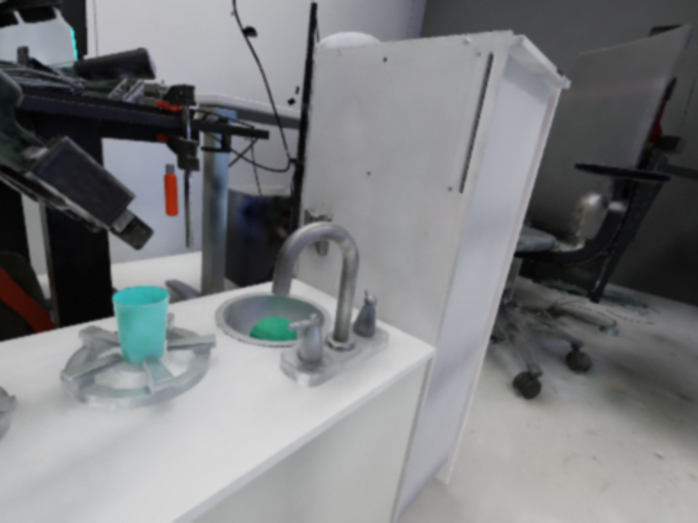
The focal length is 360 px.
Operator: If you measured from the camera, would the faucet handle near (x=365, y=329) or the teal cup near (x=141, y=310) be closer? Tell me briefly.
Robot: Closer: the teal cup
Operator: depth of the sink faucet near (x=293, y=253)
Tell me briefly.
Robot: Approximately 360 mm.
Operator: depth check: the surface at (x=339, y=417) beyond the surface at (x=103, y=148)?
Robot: no
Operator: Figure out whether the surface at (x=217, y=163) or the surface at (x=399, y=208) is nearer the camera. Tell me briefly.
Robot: The surface at (x=399, y=208) sits closer.
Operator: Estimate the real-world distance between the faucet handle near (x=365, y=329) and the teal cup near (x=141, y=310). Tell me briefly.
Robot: That's roughly 256 mm.
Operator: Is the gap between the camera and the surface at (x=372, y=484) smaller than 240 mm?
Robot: no
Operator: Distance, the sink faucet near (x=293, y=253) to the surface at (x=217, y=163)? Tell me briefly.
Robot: Estimated: 1028 mm.
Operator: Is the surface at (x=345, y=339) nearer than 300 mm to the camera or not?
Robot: no
